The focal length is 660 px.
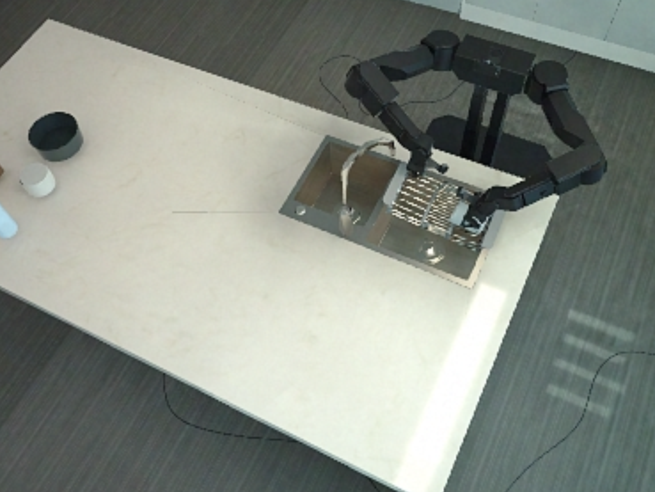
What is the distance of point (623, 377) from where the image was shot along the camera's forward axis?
9.491 feet

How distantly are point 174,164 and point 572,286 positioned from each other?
187.7 centimetres

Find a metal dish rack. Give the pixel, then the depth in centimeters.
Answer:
(492,231), 235.6 centimeters

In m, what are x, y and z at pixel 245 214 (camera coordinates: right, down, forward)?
(-0.303, -0.119, 2.458)

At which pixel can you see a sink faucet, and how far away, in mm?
(345, 230), 2346 mm

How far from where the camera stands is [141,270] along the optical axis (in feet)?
7.733

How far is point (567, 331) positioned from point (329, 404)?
1412mm

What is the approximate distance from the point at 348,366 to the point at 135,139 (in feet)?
4.230

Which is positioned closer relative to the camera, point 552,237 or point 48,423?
point 48,423

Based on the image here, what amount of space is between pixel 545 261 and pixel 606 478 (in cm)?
98.5

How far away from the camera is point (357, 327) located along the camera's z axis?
220.9 centimetres

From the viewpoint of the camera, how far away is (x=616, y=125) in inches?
140.78

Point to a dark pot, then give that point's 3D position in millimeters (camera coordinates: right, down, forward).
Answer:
(57,141), at (-1102, -428, 2671)

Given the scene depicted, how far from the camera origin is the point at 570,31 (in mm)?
3773

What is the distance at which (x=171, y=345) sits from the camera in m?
2.207

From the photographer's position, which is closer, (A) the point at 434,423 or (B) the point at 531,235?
(A) the point at 434,423

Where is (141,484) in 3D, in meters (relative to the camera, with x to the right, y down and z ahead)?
(-0.779, 0.994, 2.753)

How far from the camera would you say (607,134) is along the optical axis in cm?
354.9

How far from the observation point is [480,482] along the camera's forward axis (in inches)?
106.41

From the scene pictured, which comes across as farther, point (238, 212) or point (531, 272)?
point (531, 272)
